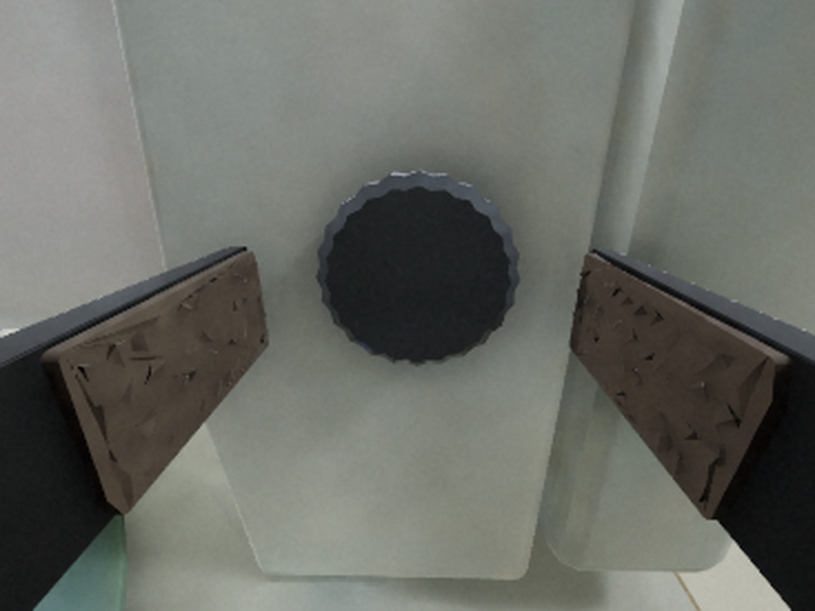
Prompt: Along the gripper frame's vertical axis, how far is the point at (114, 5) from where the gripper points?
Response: Up by 6.6 centimetres.

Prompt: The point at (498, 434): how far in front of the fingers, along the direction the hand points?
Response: 1.9 centimetres.

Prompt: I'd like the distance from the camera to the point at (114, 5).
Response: 7.8 centimetres.

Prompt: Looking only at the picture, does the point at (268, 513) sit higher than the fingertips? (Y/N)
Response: N.

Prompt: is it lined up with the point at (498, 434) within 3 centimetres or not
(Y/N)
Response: N.

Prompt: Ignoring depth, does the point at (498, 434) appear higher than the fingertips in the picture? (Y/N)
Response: N.

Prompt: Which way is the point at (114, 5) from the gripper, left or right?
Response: Left.

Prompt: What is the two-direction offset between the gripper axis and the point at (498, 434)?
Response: Right by 2.8 centimetres / down by 5.9 centimetres.

